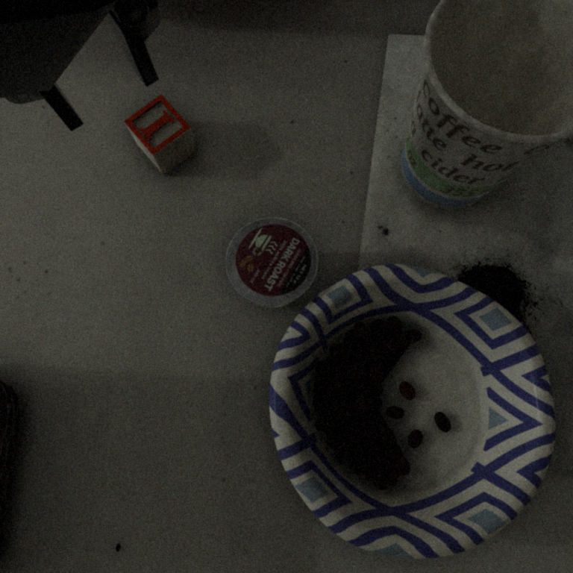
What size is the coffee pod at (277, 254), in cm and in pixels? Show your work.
True size: about 5.1 cm
Edges: (239, 293), (304, 229)
Apparent size = sqrt((304 - 239)^2 + (293 - 229)^2) = 91 px
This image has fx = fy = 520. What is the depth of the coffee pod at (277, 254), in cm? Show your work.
Depth = focal length * true size / apparent size = 520 * 5.1 / 91 = 29.1 cm
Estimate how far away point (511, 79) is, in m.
0.296
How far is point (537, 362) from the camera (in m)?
0.279
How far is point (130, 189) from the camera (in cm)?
34.0
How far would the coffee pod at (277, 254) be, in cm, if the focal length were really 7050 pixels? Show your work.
Depth = focal length * true size / apparent size = 7050 * 5.1 / 91 = 395.1 cm
